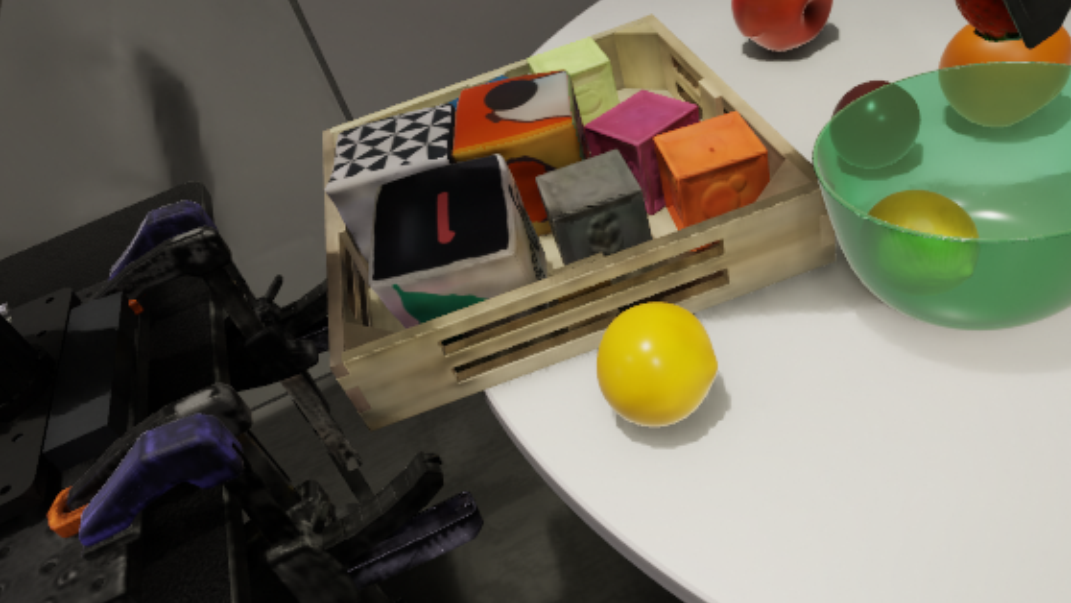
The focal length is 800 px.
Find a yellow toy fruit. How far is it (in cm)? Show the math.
Location: (640, 383)
Opposite edges: (612, 407), (698, 320)
Span in the image = √((698 - 612)² + (407 - 320)²) = 122 px
True span ≈ 5.8 cm
Distance = focal length · true span / span in the image = 800 · 5.8 / 122 = 38.0 cm
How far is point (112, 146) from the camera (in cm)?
128.9
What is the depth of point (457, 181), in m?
0.438
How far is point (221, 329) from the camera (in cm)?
52.7
